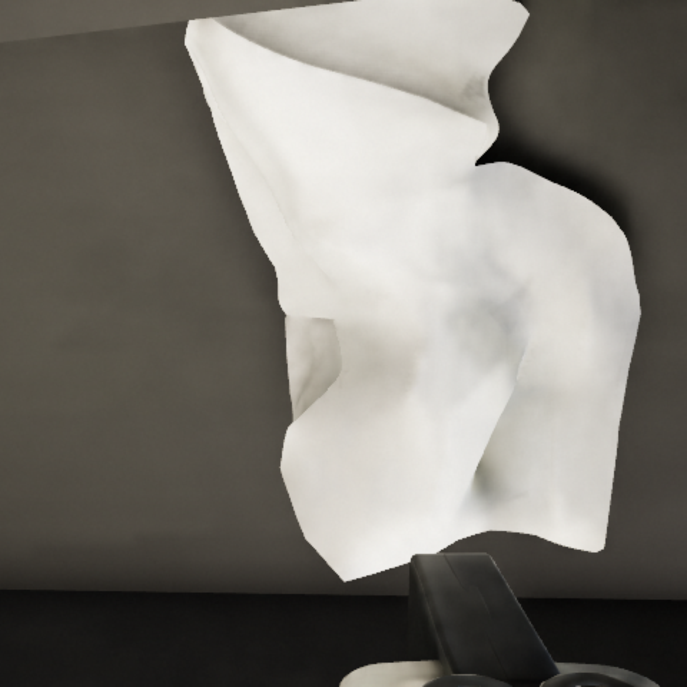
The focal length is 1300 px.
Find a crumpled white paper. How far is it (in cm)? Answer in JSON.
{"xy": [411, 342], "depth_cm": 29.5}
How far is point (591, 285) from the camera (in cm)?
30.7
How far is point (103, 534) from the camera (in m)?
0.439
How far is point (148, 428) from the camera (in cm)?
40.2
